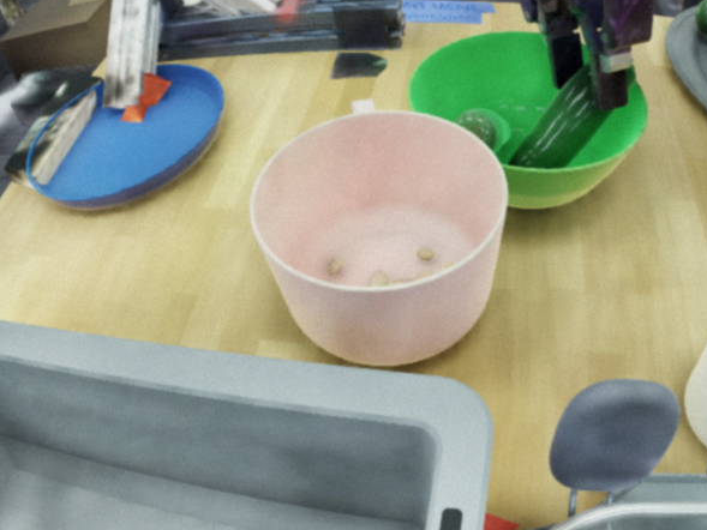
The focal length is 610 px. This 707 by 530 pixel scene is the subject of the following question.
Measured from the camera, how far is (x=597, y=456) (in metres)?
0.177

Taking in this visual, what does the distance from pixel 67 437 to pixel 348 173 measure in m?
0.217

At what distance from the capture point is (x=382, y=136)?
34.6 centimetres

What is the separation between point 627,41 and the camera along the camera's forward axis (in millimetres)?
295

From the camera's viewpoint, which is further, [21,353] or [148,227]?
[148,227]

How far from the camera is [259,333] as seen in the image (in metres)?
0.356

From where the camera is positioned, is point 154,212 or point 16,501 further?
point 154,212

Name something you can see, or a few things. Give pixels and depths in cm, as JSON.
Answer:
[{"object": "blue plate", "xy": [181, 128], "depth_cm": 49.9}, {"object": "pink container", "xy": [412, 160], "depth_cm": 35.5}]

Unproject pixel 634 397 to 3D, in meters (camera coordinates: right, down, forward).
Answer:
(0.079, 0.036, 0.156)

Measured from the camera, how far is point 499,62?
42.9 cm

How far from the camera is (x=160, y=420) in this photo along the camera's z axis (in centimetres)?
22.4

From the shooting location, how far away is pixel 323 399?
0.191m

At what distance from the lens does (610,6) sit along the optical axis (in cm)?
28.4

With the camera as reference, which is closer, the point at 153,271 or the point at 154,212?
the point at 153,271

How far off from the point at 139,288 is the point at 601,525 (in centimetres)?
31.3

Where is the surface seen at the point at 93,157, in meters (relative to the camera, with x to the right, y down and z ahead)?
(-0.226, -0.095, 0.493)

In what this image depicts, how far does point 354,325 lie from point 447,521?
132 mm

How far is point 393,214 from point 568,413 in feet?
0.768
